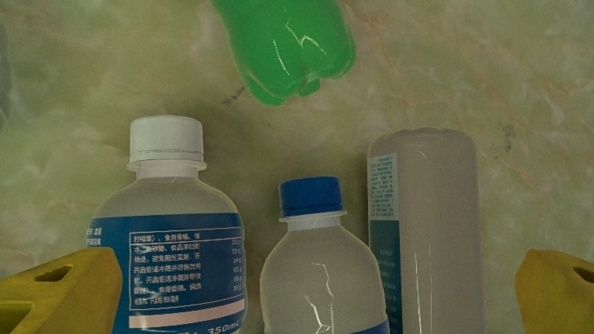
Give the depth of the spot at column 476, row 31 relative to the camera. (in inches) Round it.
~13 in
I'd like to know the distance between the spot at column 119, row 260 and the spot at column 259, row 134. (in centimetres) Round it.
~11 cm
